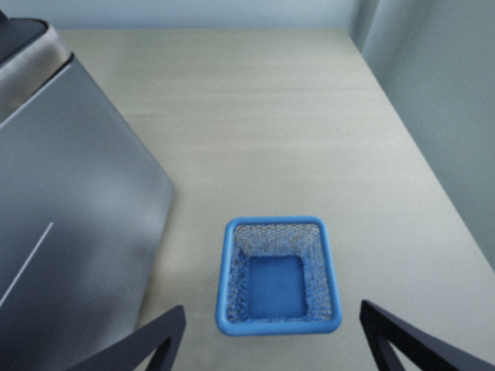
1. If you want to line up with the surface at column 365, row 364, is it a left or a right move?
right
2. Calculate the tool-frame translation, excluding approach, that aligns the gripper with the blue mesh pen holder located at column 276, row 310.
0.4 cm to the right; 7.3 cm down
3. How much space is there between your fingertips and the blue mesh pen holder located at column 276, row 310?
10.4 cm
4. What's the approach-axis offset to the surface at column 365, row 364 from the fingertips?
4.3 cm
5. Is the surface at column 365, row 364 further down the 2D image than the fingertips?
yes
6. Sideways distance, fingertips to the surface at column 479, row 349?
20.6 cm to the right
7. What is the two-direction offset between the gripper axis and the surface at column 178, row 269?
11.3 cm to the left; 4.5 cm down
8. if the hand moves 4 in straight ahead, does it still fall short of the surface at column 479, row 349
no
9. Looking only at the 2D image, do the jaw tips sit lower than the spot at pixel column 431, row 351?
no
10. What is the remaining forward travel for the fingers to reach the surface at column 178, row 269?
11.0 cm
